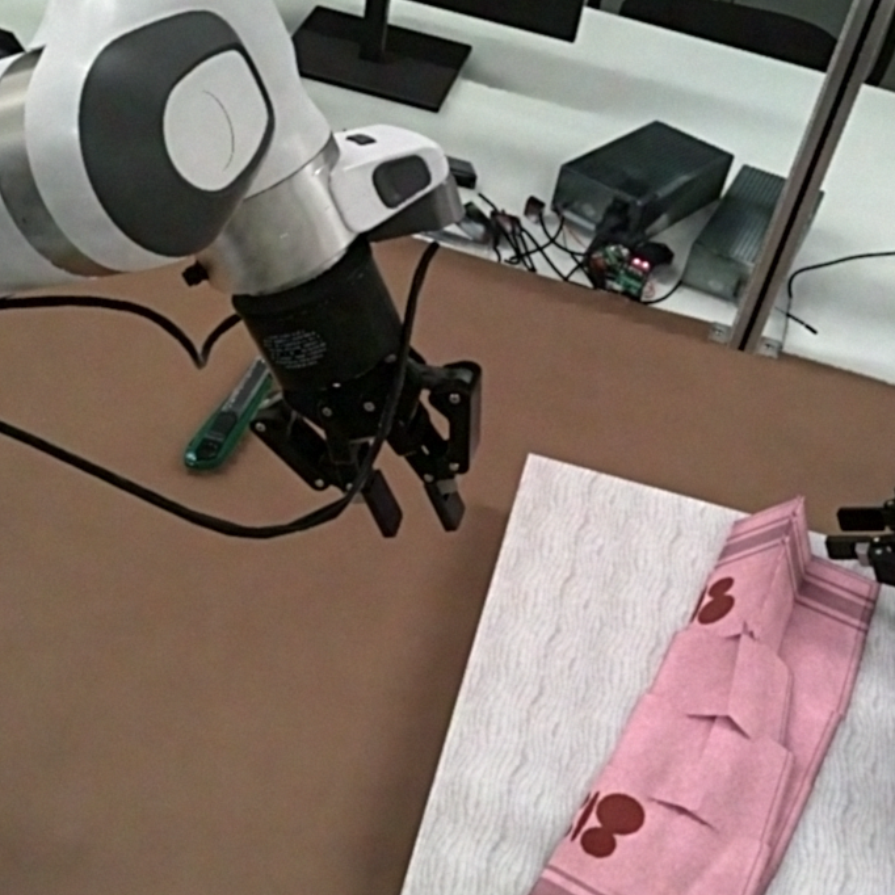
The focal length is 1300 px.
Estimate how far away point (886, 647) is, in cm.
107.3
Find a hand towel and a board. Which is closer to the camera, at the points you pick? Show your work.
Hand towel: pixel (671, 795), depth ≈ 91.2 cm
Board: pixel (546, 624), depth ≈ 103.6 cm
Compare the depths: 91.2 < 103.6
Answer: hand towel
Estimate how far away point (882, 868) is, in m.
0.922
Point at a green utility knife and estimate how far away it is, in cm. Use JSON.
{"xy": [238, 408], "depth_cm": 124.3}
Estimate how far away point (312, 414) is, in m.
0.709
